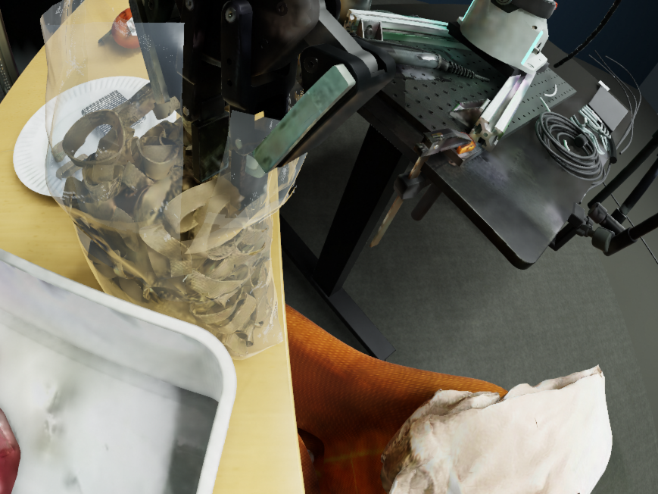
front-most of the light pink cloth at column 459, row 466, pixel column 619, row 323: light pink cloth at column 459, row 466
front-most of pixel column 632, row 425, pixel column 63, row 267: pixel column 63, row 267
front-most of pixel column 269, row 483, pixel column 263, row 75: pixel column 263, row 75
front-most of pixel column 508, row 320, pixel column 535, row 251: pixel column 535, row 251
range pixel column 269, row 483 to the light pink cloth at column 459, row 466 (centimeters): 17
